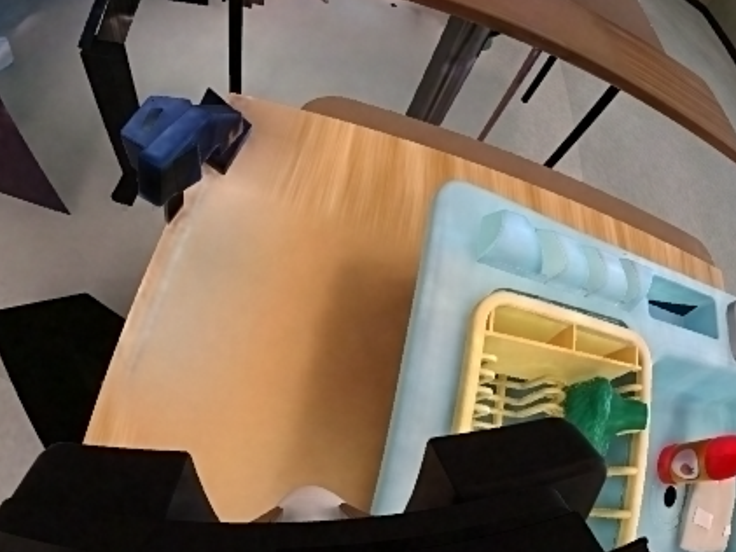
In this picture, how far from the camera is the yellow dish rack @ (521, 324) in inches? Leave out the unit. 9.3
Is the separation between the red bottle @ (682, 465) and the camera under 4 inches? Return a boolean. false
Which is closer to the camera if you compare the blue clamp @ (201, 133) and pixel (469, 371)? pixel (469, 371)
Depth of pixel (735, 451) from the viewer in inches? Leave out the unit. 8.3
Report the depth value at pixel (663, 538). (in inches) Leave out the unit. 10.0
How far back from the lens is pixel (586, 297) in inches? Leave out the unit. 9.6
